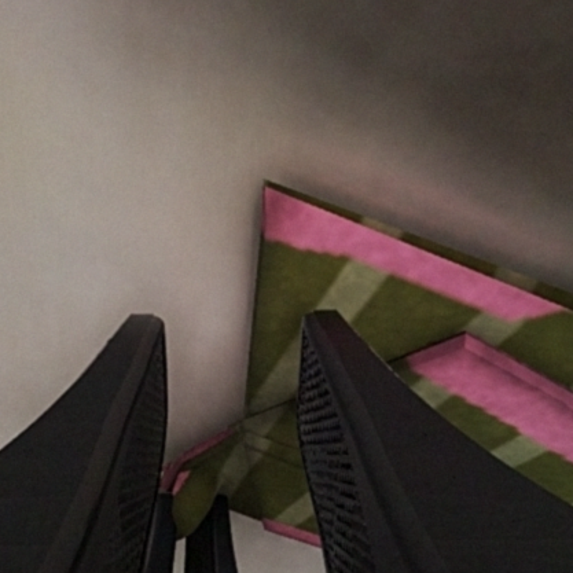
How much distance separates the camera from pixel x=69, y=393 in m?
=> Maybe 0.076 m.
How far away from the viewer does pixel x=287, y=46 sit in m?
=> The depth is 0.093 m.
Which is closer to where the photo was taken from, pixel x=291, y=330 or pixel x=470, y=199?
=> Pixel x=470, y=199 is nearer.
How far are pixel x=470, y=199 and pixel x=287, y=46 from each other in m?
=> Around 0.041 m.
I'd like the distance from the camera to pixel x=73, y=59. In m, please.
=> Pixel x=73, y=59 sits about 0.102 m away.
